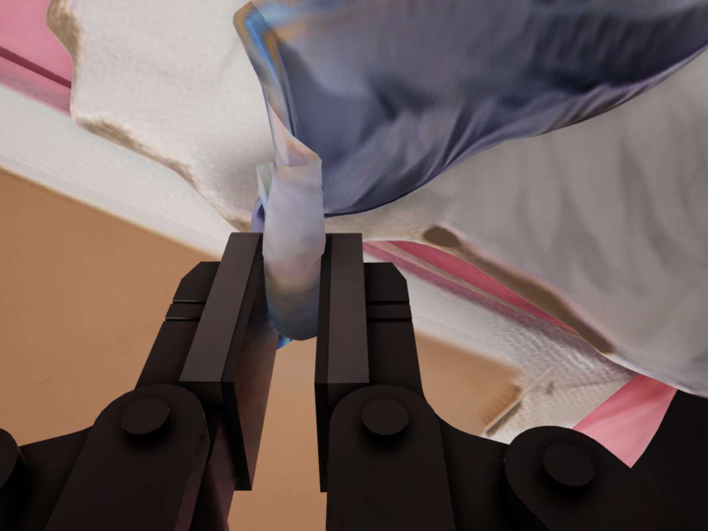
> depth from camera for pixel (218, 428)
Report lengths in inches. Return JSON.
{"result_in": 2.8}
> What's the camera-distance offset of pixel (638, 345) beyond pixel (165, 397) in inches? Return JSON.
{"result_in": 6.0}
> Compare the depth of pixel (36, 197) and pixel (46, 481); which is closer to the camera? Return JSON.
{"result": "pixel (46, 481)"}
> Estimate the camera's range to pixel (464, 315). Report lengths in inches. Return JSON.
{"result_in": 10.1}
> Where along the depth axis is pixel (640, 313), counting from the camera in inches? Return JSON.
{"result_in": 8.3}
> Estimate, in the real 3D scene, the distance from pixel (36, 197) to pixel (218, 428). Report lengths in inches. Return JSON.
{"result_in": 7.5}
